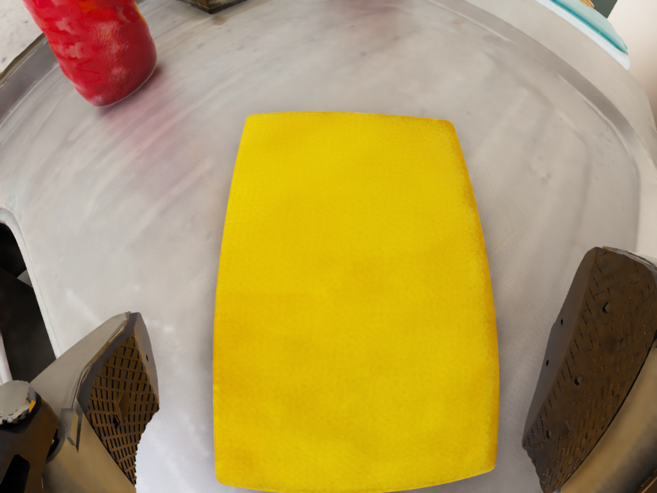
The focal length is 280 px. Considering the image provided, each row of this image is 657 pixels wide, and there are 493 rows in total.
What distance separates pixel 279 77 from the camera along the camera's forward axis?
13.0 cm

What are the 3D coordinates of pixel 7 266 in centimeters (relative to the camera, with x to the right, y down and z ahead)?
(-31.6, 1.9, 14.9)

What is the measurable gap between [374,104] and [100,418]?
0.145m

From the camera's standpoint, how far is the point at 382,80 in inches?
5.12

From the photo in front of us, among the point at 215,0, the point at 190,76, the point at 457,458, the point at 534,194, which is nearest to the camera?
the point at 457,458

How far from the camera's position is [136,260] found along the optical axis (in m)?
0.094

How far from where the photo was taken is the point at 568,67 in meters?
0.146

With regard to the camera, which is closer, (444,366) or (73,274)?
(444,366)

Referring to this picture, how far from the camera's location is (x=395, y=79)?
13.1 centimetres

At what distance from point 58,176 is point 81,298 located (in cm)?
8.7

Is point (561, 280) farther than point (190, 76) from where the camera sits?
No

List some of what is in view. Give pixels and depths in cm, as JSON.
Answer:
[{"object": "yellow sponge", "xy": [320, 253], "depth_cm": 7.1}]

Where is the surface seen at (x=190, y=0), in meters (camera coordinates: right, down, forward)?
(-0.127, -0.227, 0.171)

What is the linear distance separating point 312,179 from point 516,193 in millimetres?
94

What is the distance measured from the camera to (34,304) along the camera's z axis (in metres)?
0.138

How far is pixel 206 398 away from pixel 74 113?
0.214m

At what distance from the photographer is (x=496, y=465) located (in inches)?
2.70

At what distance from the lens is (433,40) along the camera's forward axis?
5.92 inches
